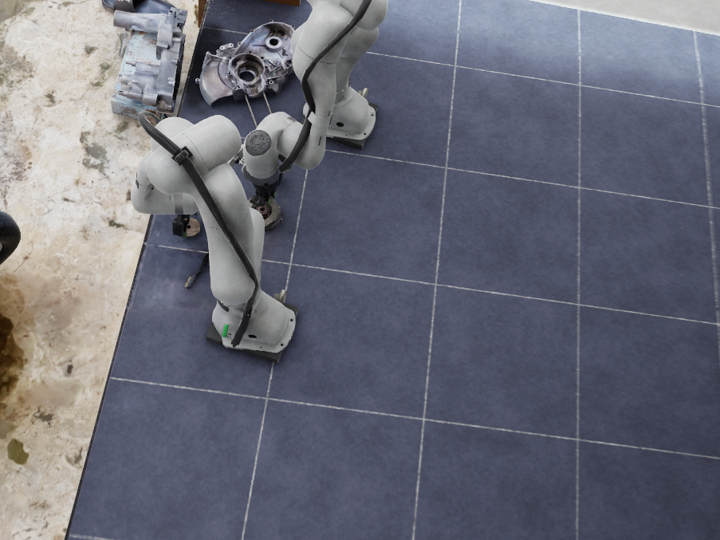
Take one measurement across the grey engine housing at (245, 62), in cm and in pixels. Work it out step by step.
Actual size ≈ 24.8 cm
Edge pixels: (217, 49), (286, 81)
Apparent size = sqrt((286 - 217)^2 + (81 - 49)^2) = 76 px
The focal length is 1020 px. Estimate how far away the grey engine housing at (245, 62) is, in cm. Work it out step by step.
Distance from the camera = focal length * actual size / apparent size = 1020 * 24.8 / 76 = 332.8 cm
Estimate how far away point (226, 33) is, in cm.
330.2
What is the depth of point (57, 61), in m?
3.38
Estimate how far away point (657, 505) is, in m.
2.68
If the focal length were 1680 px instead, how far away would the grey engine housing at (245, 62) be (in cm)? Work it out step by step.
Distance from the camera = focal length * actual size / apparent size = 1680 * 24.8 / 76 = 548.2 cm
